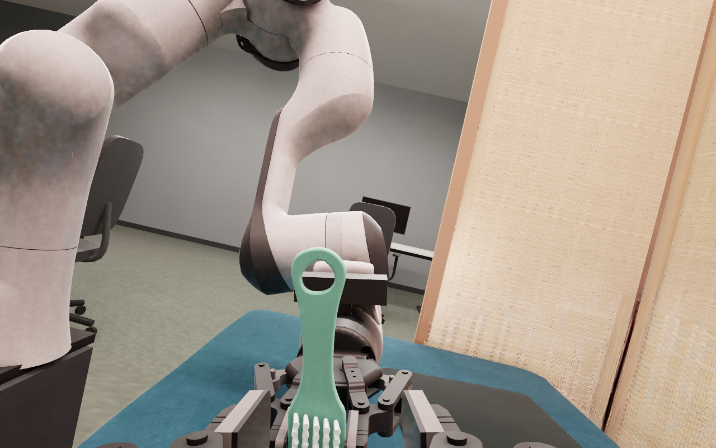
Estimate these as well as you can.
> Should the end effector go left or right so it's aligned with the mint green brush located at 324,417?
Left.
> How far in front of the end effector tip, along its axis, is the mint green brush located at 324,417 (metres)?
0.100m.
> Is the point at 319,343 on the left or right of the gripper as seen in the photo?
Left.
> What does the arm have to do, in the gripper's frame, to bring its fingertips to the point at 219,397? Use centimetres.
Left: 17.2cm, then down: 12.1cm, then forward: 37.8cm.
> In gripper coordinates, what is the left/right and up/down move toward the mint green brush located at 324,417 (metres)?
Left: 0.013m, then down: 0.037m.
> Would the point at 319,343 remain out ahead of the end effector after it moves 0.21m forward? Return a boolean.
False
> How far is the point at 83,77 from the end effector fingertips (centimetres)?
44.1cm.
